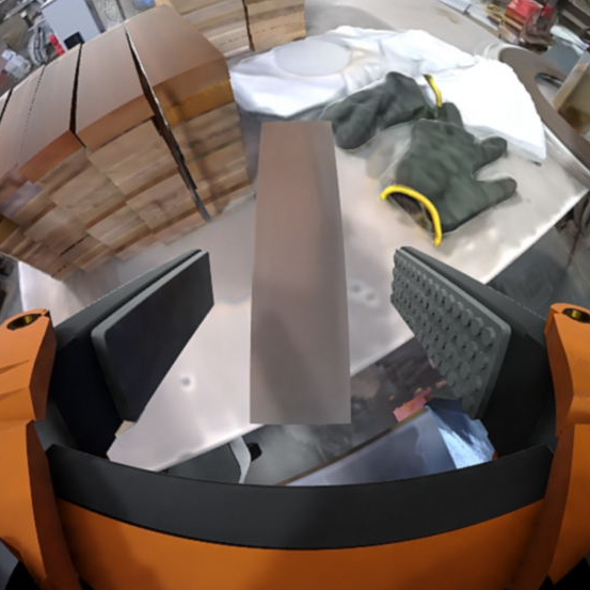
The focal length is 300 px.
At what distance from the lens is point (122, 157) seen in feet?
0.49

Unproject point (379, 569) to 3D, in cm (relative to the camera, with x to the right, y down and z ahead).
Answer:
(0.5, 1.6, 1.1)

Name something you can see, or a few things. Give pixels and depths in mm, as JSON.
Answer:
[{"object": "open grey glove", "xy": [437, 189], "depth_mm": 255}]

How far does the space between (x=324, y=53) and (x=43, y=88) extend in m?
0.36

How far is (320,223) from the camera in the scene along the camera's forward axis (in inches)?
5.88

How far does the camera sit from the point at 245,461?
763mm

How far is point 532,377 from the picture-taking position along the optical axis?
34 millimetres

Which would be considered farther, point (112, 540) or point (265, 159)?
point (265, 159)

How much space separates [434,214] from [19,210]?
1.129 ft

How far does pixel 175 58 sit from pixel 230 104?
0.05 m

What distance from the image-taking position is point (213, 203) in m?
0.24

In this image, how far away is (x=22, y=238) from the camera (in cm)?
18.1

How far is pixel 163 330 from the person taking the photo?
0.07 metres

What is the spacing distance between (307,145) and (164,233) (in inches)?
5.80

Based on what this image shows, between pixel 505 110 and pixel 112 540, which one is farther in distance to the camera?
pixel 505 110

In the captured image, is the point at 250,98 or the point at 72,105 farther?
the point at 250,98

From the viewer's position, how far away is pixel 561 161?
27.7 centimetres

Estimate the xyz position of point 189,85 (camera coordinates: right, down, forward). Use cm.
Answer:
(-6.1, -12.0, 13.5)
